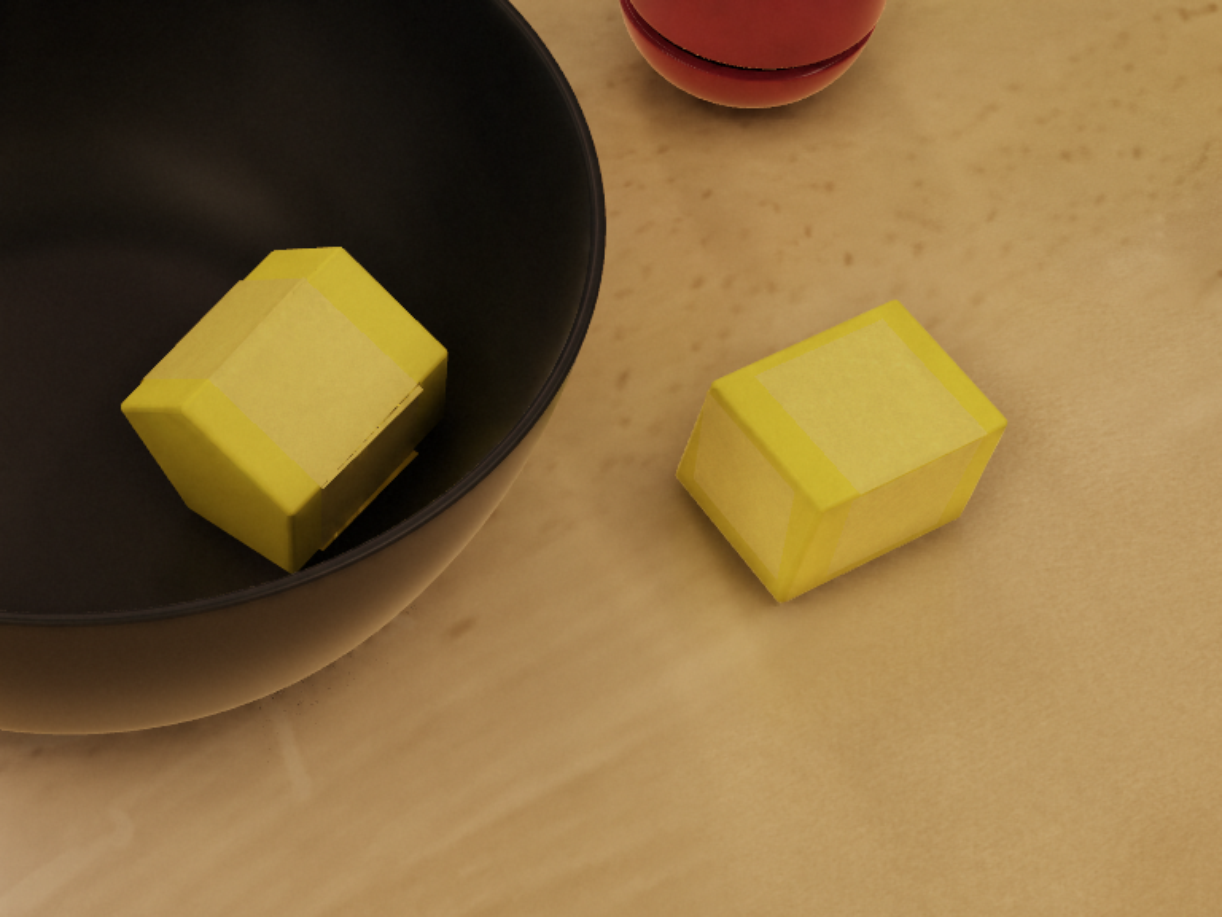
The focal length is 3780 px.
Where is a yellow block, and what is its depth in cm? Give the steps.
Location: (312, 414)
Endpoints: (203, 316), (381, 491)
Apparent size = sqrt((381 - 203)^2 + (491 - 316)^2) = 250 px
Actual size ≈ 4.2 cm
Distance from the camera = focal length * actual size / apparent size = 3780 * 4.2 / 250 = 63.5 cm
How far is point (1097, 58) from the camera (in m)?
0.738
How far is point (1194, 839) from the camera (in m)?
0.624
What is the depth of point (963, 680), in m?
0.640
